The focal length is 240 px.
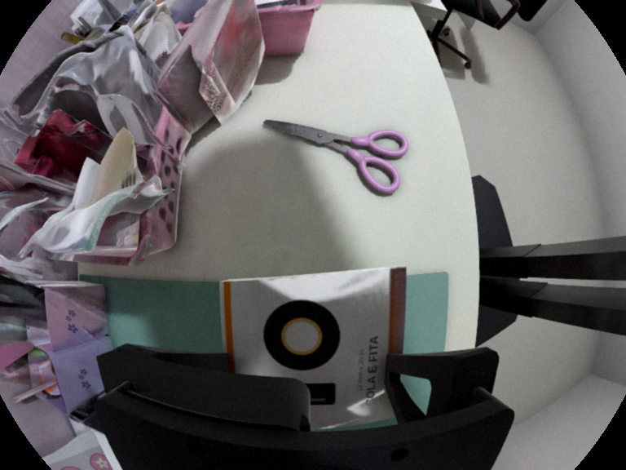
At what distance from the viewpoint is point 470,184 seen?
221mm

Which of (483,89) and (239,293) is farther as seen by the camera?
(483,89)

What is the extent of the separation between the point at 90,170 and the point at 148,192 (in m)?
0.054

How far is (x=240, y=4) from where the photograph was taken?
0.124 metres

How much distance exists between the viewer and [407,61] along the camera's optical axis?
237mm

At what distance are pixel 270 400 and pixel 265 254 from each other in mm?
172

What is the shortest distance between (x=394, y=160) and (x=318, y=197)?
86 millimetres

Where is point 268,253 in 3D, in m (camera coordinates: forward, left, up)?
(0.215, 0.040, -0.016)

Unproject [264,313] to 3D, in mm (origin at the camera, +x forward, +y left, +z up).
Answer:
(126, 27, -43)

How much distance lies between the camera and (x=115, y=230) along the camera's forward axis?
0.214 m

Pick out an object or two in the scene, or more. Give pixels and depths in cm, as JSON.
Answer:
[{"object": "lilac pen cup", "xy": [81, 373], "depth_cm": 13.5}, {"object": "packet", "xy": [225, 73], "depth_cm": 17.9}]

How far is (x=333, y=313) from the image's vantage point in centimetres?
12.6

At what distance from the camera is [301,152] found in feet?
0.734

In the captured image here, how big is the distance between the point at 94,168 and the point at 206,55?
0.403ft

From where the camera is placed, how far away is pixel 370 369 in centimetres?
12.3

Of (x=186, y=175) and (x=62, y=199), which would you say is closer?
(x=62, y=199)

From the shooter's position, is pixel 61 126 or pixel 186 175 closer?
pixel 61 126

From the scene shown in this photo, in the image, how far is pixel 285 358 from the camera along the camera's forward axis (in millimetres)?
123
